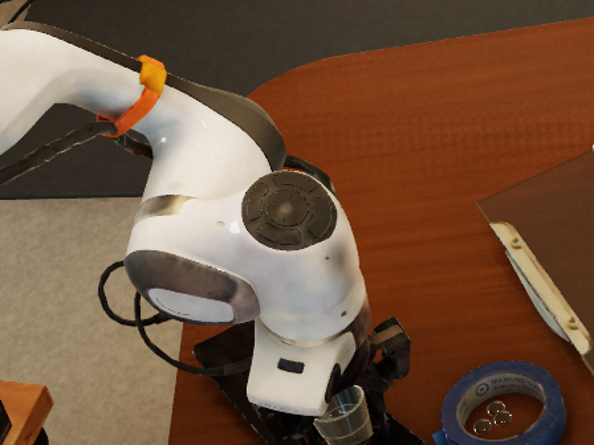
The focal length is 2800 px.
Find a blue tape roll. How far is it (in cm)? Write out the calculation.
Pixel: (463, 399)
Edge pixels: (445, 397), (562, 434)
Size in pixels = √((562 − 445)² + (434 − 397)²) = 123 px
Actual size ≈ 11.0 cm
Distance = focal length × actual size ÷ size in pixels = 2800 × 11.0 ÷ 123 = 250.4 cm
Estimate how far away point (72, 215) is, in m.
3.959
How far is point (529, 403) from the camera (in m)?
2.463
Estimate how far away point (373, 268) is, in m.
2.625
